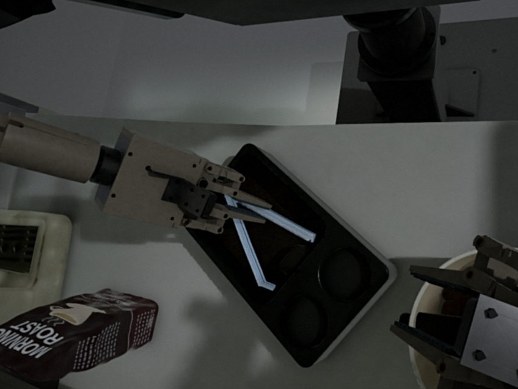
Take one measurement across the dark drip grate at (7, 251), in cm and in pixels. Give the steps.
Physical size: about 7.7 cm
Opposite edges: (4, 269), (13, 225)
Size in the image = sqrt((13 - 4)^2 + (269 - 225)^2) = 45 px
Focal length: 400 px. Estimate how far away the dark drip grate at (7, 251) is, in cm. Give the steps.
Depth = focal length * physical size / size in the image = 400 * 7.7 / 45 = 68.4 cm
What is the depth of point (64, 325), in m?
0.508
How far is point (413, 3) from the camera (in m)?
0.411
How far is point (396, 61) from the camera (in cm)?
69.3
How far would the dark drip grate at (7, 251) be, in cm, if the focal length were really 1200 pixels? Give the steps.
Depth = focal length * physical size / size in the image = 1200 * 7.7 / 45 = 205.3 cm
